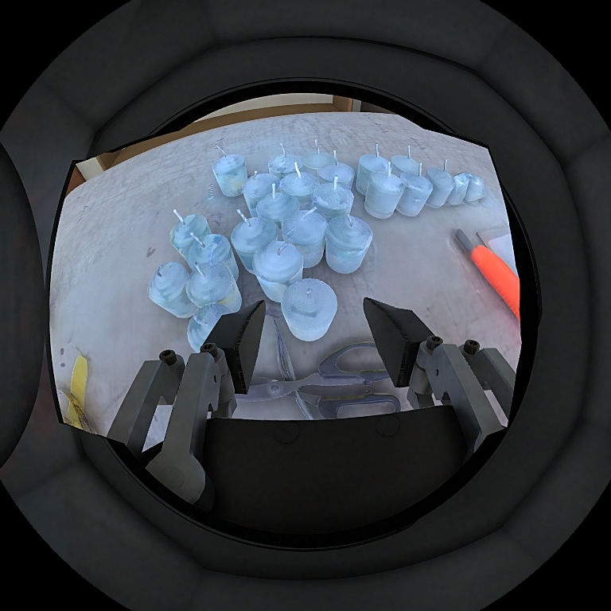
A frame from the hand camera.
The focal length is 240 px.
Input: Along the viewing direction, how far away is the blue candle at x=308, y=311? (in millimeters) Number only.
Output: 155
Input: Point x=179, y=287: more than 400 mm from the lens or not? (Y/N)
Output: N
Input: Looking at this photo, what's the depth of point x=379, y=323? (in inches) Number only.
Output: 4.0
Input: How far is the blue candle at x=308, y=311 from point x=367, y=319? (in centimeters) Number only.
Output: 4.4
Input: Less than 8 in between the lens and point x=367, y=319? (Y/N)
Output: Y
